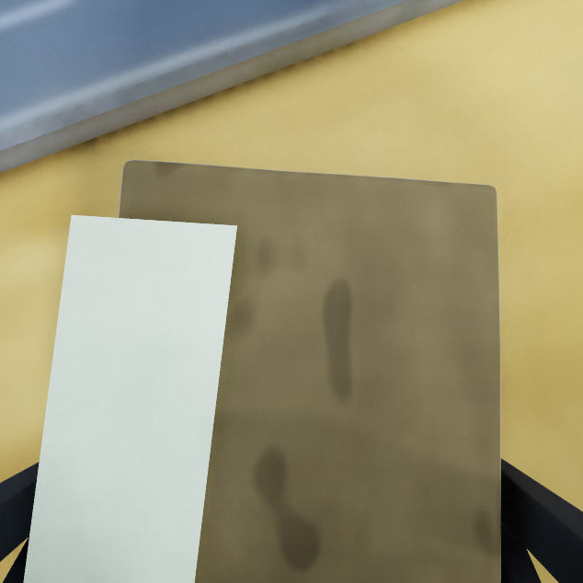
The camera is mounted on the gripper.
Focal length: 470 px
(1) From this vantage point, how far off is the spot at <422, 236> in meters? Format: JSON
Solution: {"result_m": 0.086}
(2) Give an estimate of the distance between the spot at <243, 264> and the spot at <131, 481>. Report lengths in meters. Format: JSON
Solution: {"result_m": 0.040}
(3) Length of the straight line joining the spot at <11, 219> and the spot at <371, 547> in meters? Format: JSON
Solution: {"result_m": 0.150}
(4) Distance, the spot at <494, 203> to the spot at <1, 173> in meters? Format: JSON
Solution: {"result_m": 0.158}
